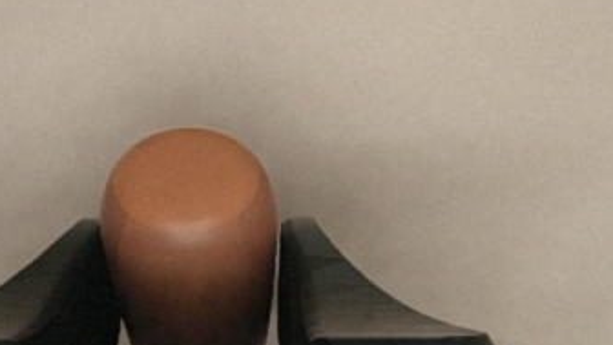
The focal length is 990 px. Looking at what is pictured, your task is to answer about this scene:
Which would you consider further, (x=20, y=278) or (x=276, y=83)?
(x=276, y=83)

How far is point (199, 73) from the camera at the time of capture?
264 mm

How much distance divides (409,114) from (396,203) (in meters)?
0.04

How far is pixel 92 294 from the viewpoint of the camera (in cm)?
15.6

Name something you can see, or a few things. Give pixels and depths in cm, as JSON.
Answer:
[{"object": "wooden rolling pin", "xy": [183, 314], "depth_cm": 15.3}]

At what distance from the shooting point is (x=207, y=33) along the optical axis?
0.836 ft

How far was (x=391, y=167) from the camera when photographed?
11.65 inches

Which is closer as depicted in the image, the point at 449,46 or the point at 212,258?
the point at 212,258

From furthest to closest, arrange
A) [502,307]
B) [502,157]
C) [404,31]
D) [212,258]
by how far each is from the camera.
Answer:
[502,307], [502,157], [404,31], [212,258]

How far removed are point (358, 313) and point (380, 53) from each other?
0.14 m

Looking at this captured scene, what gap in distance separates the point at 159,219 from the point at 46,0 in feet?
0.39

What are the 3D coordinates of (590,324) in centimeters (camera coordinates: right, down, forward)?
(10.3, 5.5, 36.4)

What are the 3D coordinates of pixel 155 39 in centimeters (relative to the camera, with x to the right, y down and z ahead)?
(-3.9, -3.4, 25.5)

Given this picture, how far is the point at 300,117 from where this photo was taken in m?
0.28

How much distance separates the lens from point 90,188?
0.29 meters

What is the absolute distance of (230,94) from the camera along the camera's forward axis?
0.27 metres

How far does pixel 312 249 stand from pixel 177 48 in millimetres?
114

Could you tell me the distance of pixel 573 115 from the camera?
0.939 feet
